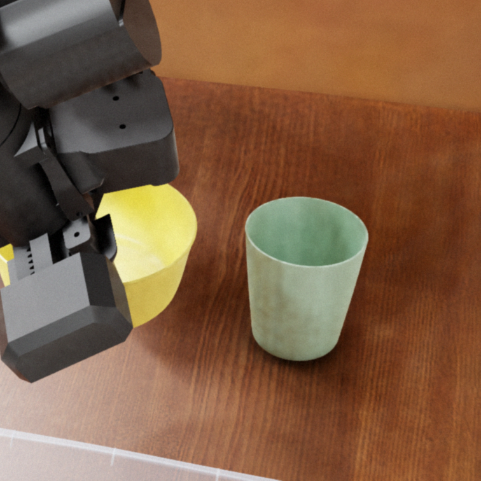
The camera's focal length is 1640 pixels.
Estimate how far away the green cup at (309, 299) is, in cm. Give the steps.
Physical span ≈ 10.3 cm
Edges: (304, 197), (313, 359)
Apparent span = √((313 − 304)² + (359 − 197)²) = 162 px
Depth = focal length × physical span / apparent span = 1640 × 10.3 / 162 = 104.3 cm
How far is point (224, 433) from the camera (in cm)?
98.1
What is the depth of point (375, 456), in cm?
97.0
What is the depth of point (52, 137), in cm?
78.0
